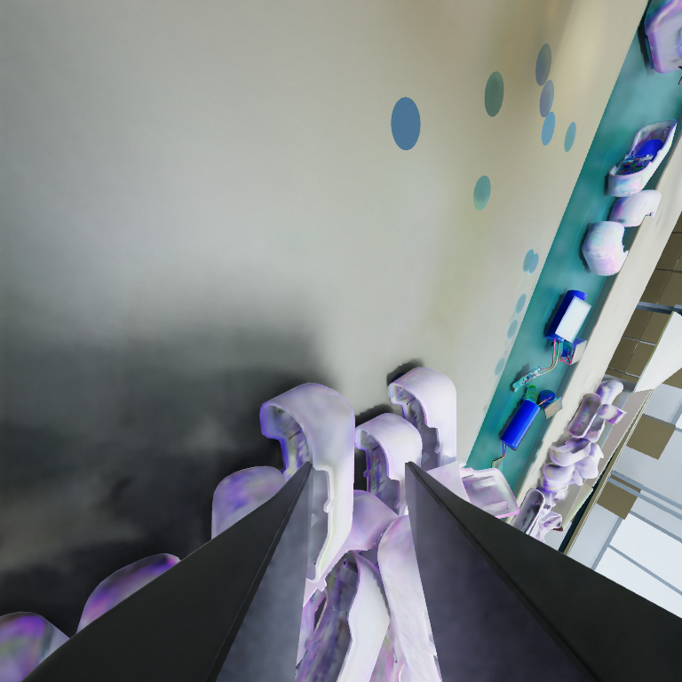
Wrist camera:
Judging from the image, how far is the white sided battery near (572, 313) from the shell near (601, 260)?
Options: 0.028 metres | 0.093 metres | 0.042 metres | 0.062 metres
0.062 metres
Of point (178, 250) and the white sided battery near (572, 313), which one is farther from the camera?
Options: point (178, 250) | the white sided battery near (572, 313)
the white sided battery near (572, 313)
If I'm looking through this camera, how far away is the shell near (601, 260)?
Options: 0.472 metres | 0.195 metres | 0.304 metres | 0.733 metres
0.304 metres
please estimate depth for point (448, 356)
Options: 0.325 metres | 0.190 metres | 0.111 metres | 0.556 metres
0.190 metres
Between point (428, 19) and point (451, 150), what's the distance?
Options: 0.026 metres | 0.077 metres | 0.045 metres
0.045 metres
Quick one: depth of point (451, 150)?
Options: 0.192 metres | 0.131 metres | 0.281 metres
0.131 metres
